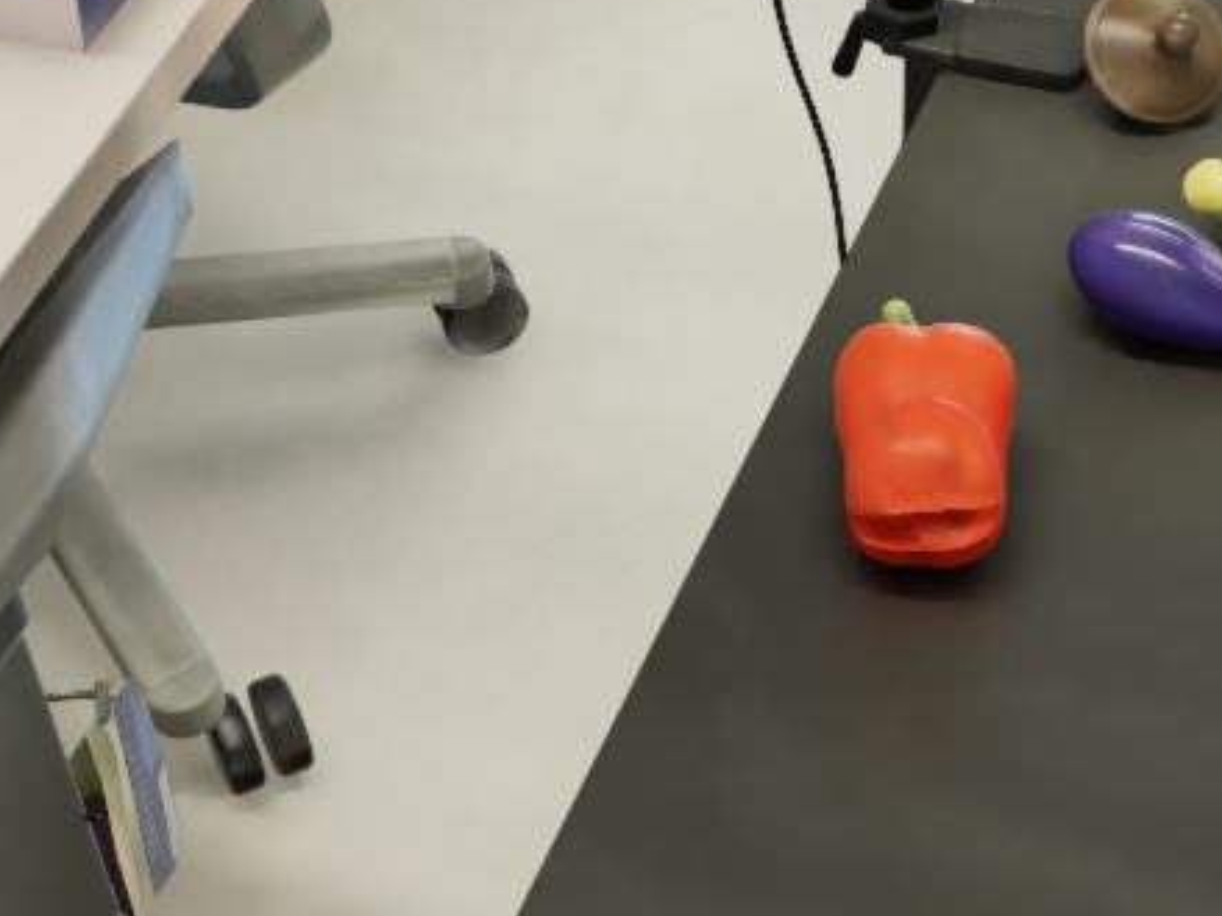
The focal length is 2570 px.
<question>Estimate the red bell pepper located at 956,427's real width, not how big it looks in the image.</question>
<answer>It measures about 45mm.</answer>
<question>How far does the camera sit from the red bell pepper located at 956,427?</question>
<answer>651mm from the camera.</answer>
<question>Depth estimate for the purple eggplant located at 1187,277, please.</question>
<answer>702mm, roughly.</answer>
